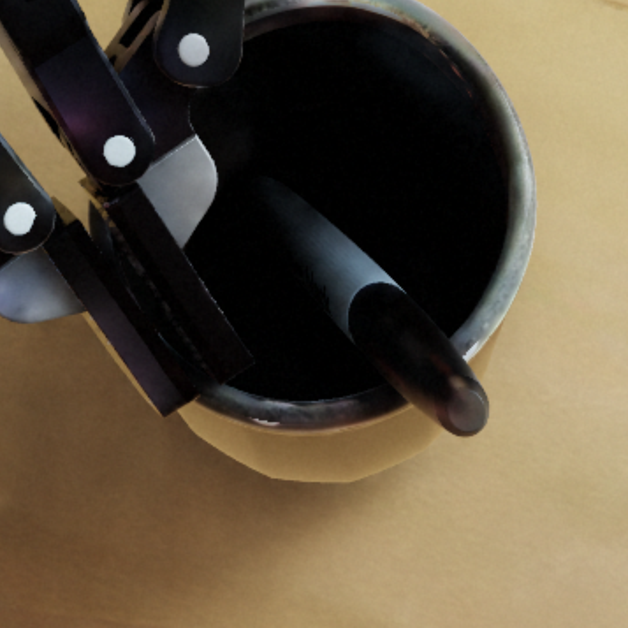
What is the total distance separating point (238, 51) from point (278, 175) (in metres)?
0.11

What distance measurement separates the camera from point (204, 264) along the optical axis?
68.4cm

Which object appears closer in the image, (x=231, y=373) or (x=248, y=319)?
(x=231, y=373)

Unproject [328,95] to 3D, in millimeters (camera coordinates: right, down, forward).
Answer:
(3, -39, 662)

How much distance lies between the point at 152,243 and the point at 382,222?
10.7 cm

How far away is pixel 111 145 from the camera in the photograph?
1.889 feet

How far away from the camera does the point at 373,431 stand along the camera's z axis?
616mm

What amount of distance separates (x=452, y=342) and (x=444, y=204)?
8.4 centimetres

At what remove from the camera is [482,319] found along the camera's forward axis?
59.8cm

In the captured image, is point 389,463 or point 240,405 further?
point 389,463

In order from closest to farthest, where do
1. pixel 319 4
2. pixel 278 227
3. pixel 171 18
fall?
pixel 171 18, pixel 319 4, pixel 278 227

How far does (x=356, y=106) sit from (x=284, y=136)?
0.68 inches

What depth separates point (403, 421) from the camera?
2.028 ft

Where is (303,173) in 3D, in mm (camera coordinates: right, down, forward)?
(-2, -26, 687)

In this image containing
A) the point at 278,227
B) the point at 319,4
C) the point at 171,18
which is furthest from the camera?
the point at 278,227

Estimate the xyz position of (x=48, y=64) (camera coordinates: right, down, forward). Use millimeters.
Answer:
(-41, -39, 570)

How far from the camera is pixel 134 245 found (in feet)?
1.91

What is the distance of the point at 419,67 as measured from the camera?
2.064 ft

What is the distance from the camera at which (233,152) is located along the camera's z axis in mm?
667

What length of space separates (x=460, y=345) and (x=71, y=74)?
0.08 metres

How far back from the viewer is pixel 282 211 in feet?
2.15

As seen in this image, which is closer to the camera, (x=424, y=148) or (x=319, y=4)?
(x=319, y=4)

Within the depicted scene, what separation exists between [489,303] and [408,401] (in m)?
0.02
